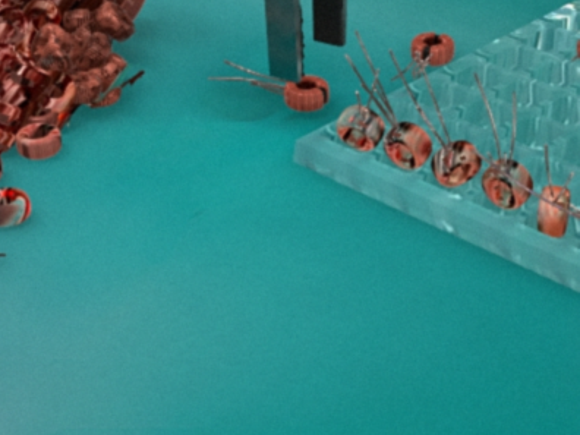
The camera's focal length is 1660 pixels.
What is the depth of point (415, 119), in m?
0.981
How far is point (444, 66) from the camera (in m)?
1.022
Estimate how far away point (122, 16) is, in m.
1.074
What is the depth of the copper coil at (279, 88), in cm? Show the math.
True span ≈ 7.3 cm
Edges: (215, 77), (329, 97)
Span in pixels = sqrt((329 - 215)^2 + (97 - 77)^2) = 116 px
Depth = focal length * true span / span in pixels = 1660 * 7.3 / 116 = 104.5 cm
